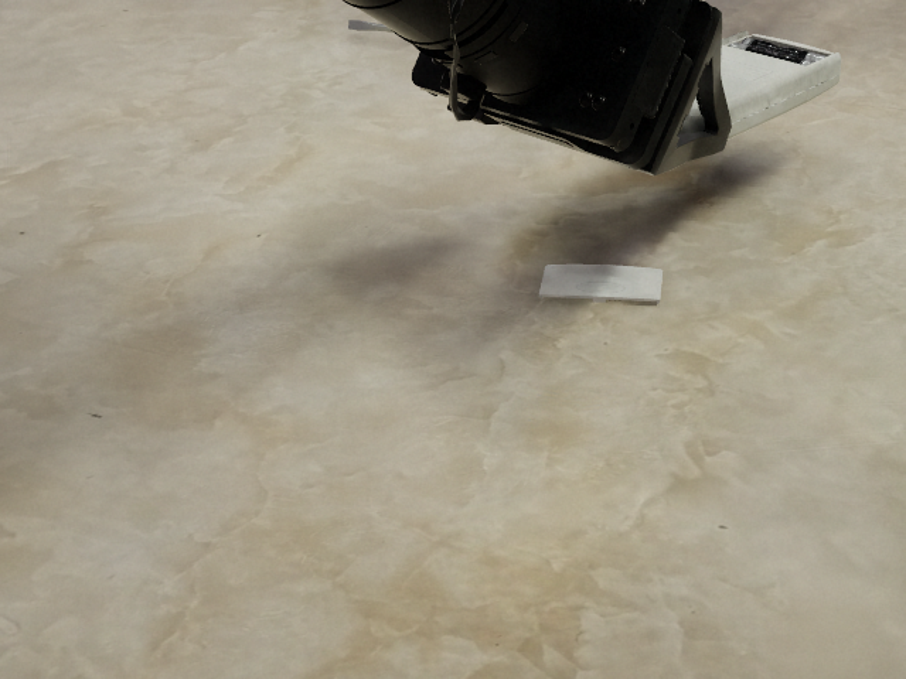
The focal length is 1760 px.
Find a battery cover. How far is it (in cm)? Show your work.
Location: (640, 280)
Endpoints: (542, 282), (660, 284)
Size in the image = √((660 - 542)² + (284 - 282)²) = 118 px
Actual size ≈ 4.8 cm
Distance = focal length · actual size / size in the image = 1760 · 4.8 / 118 = 71.6 cm
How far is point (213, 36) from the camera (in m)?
1.008
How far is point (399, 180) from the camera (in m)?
0.814
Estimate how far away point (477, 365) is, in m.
0.656
